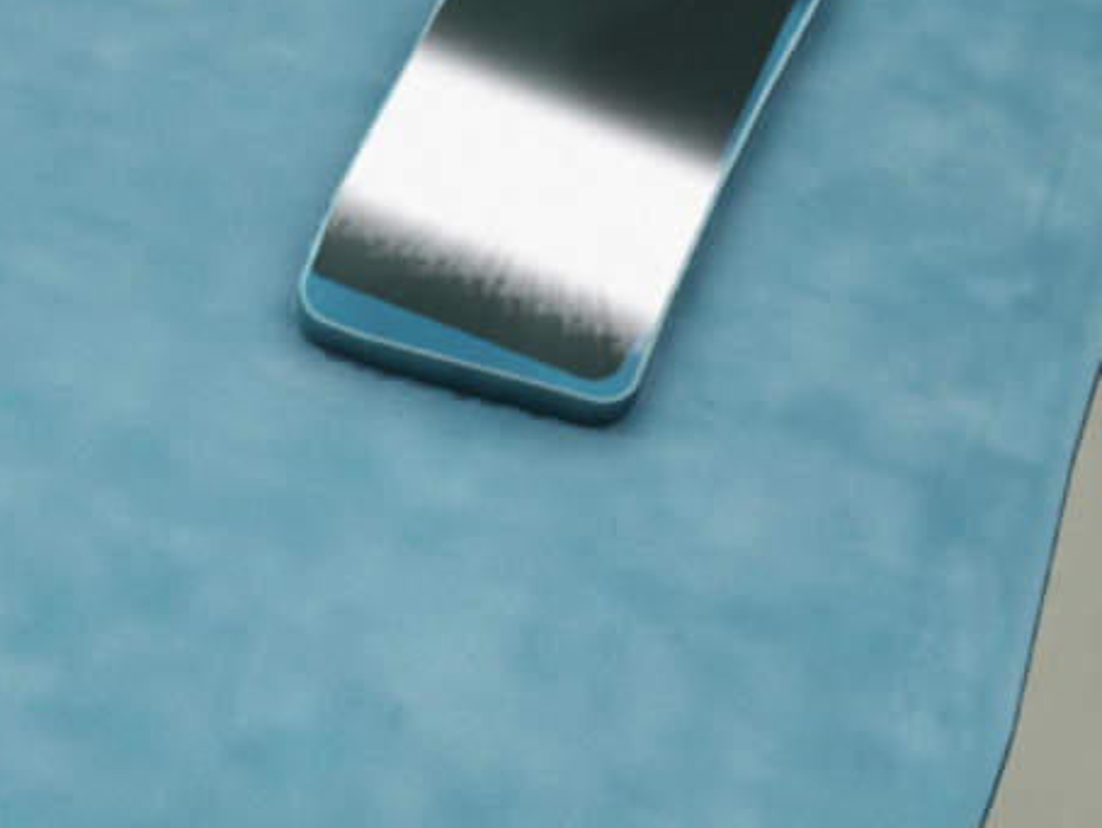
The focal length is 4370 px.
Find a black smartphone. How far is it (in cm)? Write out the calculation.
Location: (605, 200)
Endpoints: (407, 53), (721, 201)
Apparent size = sqrt((721 - 407)^2 + (201 - 53)^2) = 347 px
Real size ≈ 7.9 cm
Distance = focal length * real size / apparent size = 4370 * 7.9 / 347 = 99.5 cm
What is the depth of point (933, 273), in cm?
97.6
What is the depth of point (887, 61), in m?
1.02
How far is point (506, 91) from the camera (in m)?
0.98
